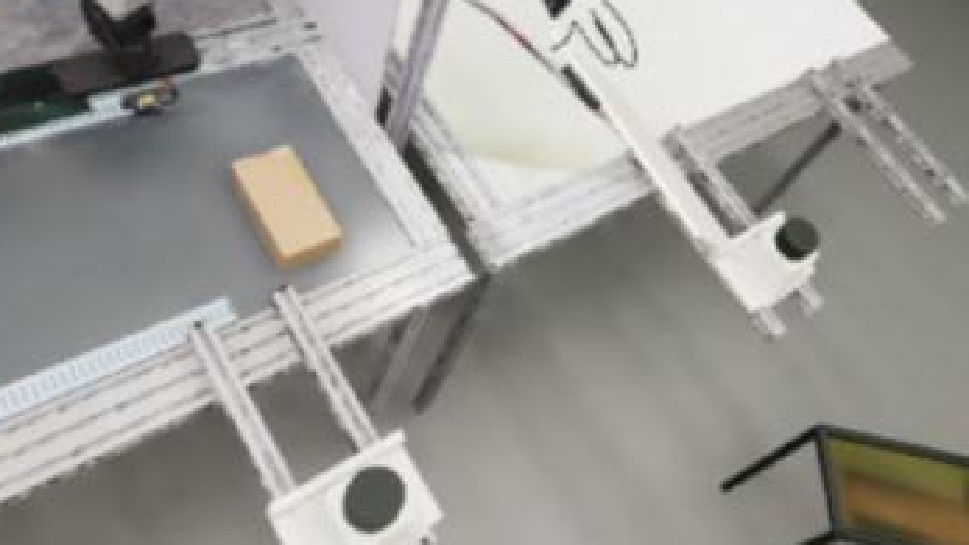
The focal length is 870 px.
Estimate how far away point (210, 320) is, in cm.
119.0
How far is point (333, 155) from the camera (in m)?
1.411
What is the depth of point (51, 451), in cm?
103.5
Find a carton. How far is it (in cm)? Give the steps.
Position in the image: (266, 199)
Edges: (255, 153), (315, 258)
Size in pixels = √((315 − 255)² + (258 − 153)²) = 121 px
True size ≈ 18.9 cm
Distance from the camera = focal length × true size ÷ size in pixels = 870 × 18.9 ÷ 121 = 135.9 cm
